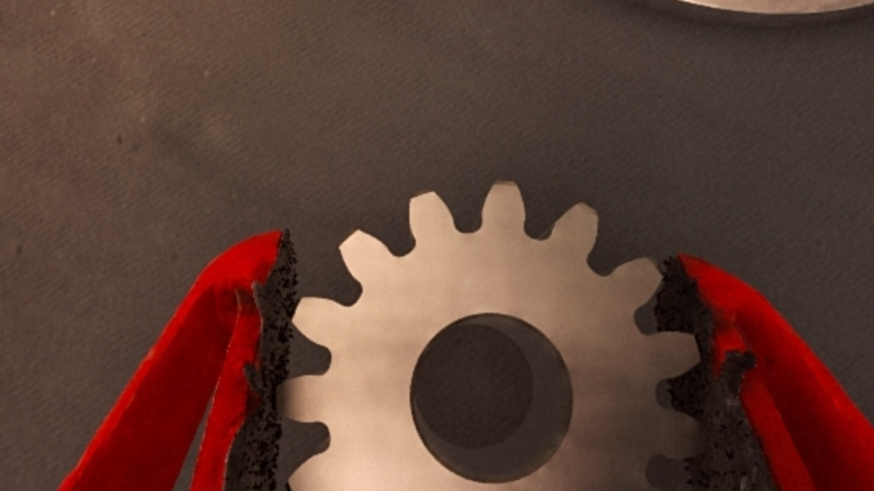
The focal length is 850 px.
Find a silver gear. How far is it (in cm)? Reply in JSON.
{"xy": [576, 422], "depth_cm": 8.1}
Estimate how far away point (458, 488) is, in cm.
8.0
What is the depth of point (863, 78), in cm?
16.6
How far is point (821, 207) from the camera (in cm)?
16.0
